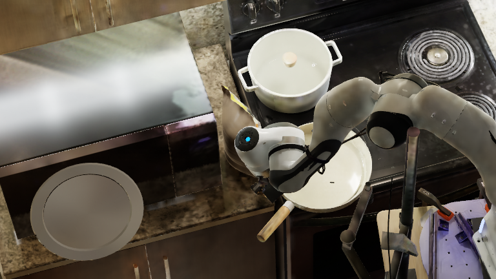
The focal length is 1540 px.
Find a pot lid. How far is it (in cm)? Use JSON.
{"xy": [281, 75], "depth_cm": 447.8}
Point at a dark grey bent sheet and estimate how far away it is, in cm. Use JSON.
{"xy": [407, 247], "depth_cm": 360.6}
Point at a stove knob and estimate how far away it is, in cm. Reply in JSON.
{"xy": [251, 4], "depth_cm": 447.1}
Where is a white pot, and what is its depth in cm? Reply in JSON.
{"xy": [301, 101], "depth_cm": 447.2}
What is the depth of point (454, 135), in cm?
365.1
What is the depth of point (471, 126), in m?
3.639
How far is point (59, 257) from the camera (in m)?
4.380
